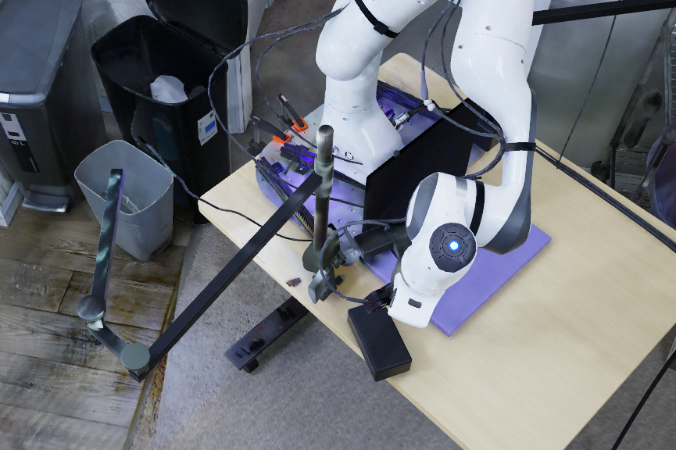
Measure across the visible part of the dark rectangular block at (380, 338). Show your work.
True size ≈ 8.4 cm
Edges: (359, 348), (398, 331)
Size in the image = √((398 - 359)² + (348 - 331)²) = 43 px
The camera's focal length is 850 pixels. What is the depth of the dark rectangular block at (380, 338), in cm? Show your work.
Depth = focal length · true size / size in the image = 850 · 8.4 / 43 = 166.0 cm
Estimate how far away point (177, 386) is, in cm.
243.1
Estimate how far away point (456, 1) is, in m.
1.382
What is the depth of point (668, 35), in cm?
223.1
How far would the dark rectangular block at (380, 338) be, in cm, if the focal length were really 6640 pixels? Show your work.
Depth = focal length · true size / size in the image = 6640 · 8.4 / 43 = 1297.1 cm
